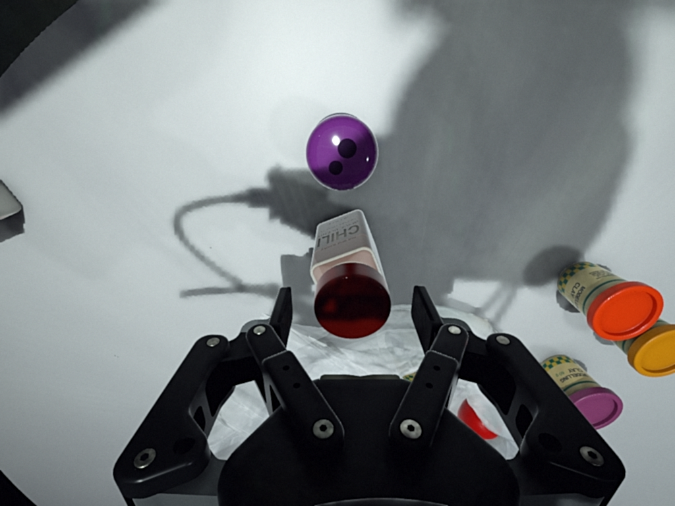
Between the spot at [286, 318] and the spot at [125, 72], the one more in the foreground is the spot at [286, 318].
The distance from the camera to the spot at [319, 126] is 18.1 centimetres.
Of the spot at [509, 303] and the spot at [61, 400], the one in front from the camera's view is the spot at [509, 303].
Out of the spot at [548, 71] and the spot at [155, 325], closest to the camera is the spot at [548, 71].
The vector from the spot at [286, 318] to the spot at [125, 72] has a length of 20.9 centimetres.
